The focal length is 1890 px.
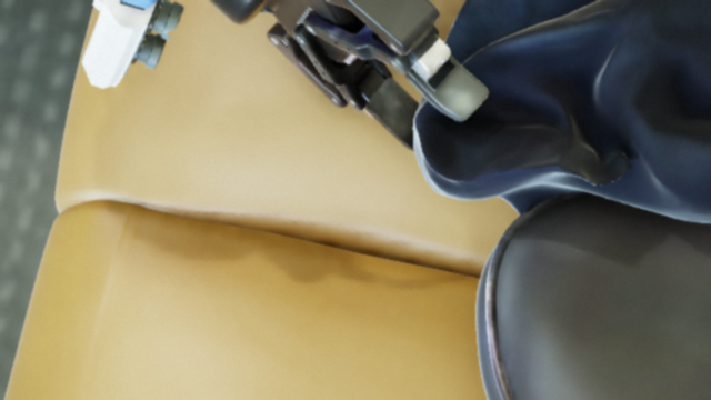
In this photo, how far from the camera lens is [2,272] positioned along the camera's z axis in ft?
4.890

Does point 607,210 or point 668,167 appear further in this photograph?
point 607,210

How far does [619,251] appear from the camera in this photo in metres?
0.960

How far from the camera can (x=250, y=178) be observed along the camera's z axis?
105.4cm

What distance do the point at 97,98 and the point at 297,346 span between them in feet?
0.636

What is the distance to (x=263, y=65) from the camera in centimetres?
105.6

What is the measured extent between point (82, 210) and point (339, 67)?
0.178 m

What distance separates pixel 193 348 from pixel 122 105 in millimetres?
154

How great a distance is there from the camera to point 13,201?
1507 mm

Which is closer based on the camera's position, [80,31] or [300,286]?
[300,286]

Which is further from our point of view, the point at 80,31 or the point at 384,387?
the point at 80,31

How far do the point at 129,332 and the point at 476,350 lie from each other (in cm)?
18.7

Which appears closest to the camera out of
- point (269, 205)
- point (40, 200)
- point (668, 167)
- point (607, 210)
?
point (668, 167)

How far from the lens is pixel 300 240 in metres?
1.057

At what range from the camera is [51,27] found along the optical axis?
5.079 ft

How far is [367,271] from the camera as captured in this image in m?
1.040

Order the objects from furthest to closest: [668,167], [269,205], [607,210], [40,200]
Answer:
1. [40,200]
2. [269,205]
3. [607,210]
4. [668,167]

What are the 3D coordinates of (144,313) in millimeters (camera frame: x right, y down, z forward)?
(-114, 62, 1022)

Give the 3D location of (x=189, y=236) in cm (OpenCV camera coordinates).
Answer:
(-9.2, 2.0, 104.8)

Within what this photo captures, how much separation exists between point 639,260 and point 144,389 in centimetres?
27.0

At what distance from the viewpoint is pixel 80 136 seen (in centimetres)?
108.3

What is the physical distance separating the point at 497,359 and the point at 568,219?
87mm

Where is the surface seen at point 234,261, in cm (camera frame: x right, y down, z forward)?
(-6.6, 3.4, 103.7)
